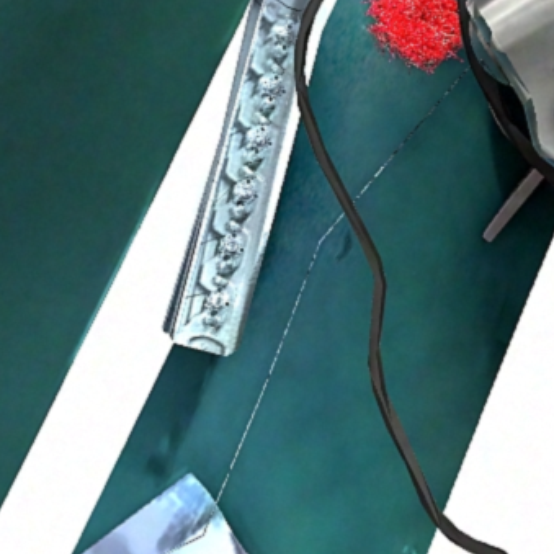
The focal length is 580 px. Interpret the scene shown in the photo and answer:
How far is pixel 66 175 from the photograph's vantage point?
336 mm

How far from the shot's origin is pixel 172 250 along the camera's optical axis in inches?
13.92

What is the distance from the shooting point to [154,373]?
0.35 meters

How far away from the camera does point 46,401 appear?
33.5cm

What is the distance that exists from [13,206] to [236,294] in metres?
0.14

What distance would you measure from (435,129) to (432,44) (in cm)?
5.7

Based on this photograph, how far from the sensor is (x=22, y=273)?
1.083 feet

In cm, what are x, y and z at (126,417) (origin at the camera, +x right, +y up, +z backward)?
(-9.1, -8.4, -34.8)

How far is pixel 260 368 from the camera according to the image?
371mm

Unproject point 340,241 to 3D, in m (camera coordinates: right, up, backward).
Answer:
(0.040, 0.024, -0.385)

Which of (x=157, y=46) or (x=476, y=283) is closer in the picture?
(x=157, y=46)

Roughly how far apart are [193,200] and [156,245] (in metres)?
0.04

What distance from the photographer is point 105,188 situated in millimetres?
343

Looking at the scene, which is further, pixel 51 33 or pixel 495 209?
pixel 495 209

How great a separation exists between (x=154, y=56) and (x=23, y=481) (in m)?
0.27

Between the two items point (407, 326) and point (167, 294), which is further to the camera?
point (407, 326)

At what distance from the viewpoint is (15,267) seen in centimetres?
32.9
